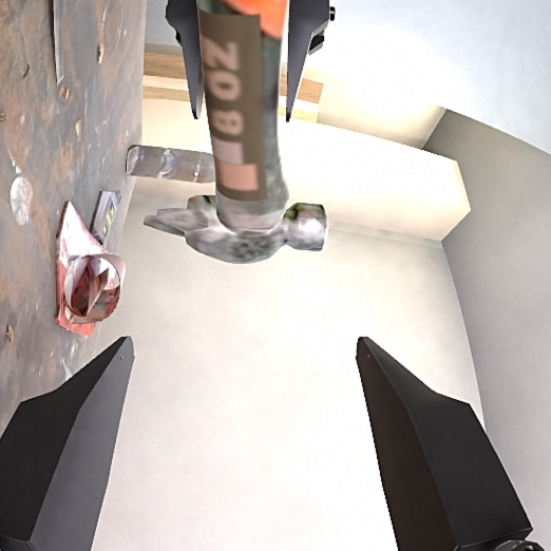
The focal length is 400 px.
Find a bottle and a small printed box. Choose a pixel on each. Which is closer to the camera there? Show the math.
Bottle: at (177, 162), depth: about 71.1 cm
Small printed box: at (100, 222), depth: about 52.3 cm
Comparison: 52.3 < 71.1
Answer: small printed box
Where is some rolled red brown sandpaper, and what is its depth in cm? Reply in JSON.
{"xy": [78, 289], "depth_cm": 45.8}
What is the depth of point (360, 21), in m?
1.509
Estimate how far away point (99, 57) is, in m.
0.392
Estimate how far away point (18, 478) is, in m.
0.046
